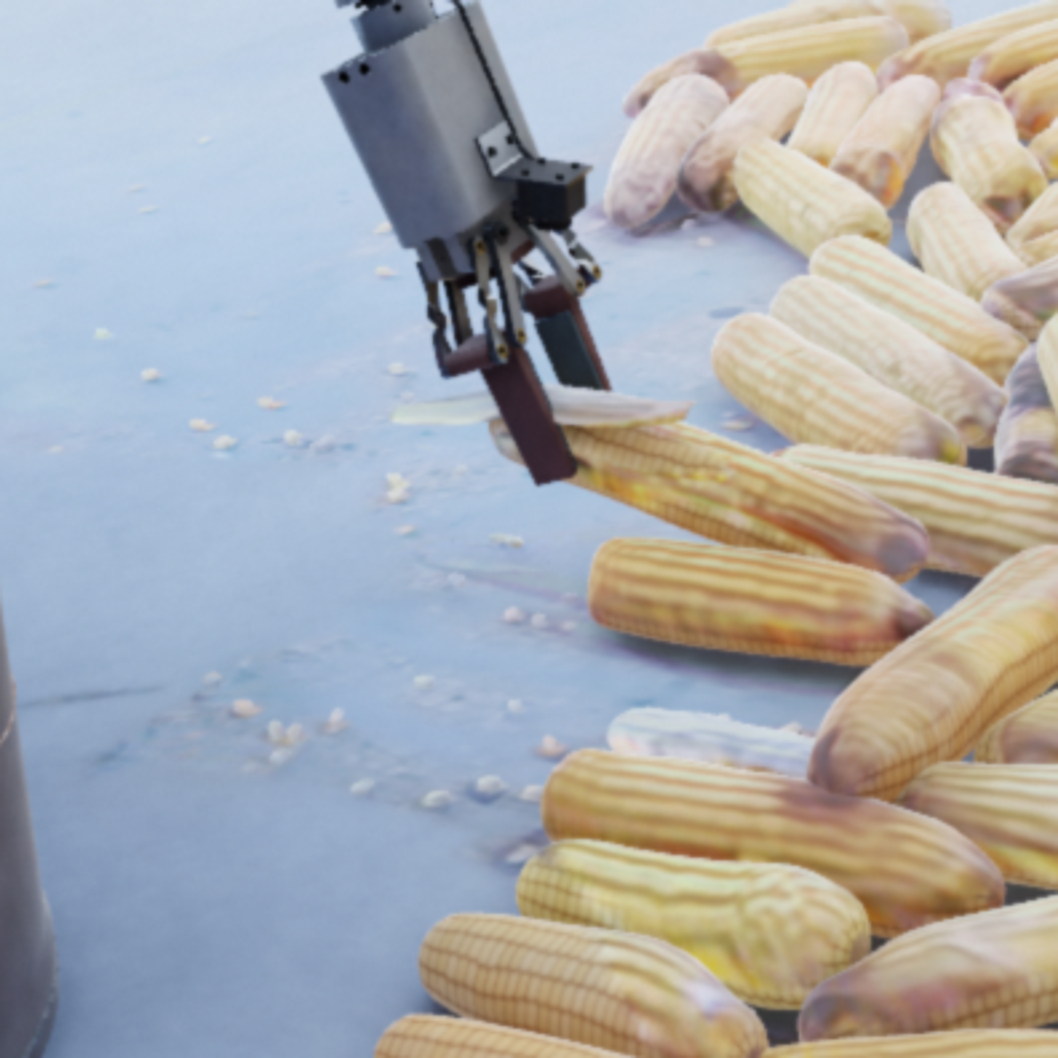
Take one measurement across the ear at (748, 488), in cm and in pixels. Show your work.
Actual size: about 17.4 cm
Edges: (553, 411), (926, 559)
Size in the image = sqrt((926 - 553)^2 + (559 - 411)^2) = 401 px
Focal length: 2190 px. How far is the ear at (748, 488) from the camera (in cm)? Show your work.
Distance from the camera = focal length * actual size / size in the image = 2190 * 17.4 / 401 = 95.0 cm
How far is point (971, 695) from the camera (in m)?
0.80
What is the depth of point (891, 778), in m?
0.77
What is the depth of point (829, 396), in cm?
106.4
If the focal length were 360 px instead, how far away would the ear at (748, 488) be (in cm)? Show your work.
Distance from the camera = focal length * actual size / size in the image = 360 * 17.4 / 401 = 15.6 cm
